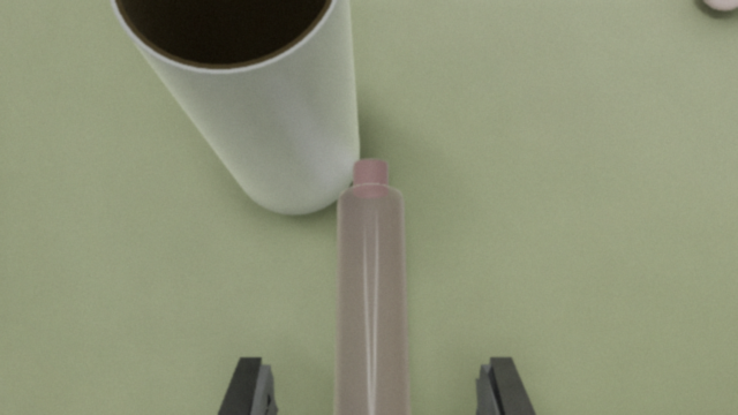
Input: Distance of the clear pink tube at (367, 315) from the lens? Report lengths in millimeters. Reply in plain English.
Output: 173 mm from the camera.
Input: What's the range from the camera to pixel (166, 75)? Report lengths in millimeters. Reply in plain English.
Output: Roughly 112 mm.
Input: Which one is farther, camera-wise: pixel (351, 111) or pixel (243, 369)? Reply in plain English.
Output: Pixel (351, 111) is more distant.
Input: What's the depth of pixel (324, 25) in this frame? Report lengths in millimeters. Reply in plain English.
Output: Its depth is about 107 mm.
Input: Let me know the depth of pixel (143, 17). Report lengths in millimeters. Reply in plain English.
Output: That's 122 mm.
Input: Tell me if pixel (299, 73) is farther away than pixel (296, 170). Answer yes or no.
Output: no
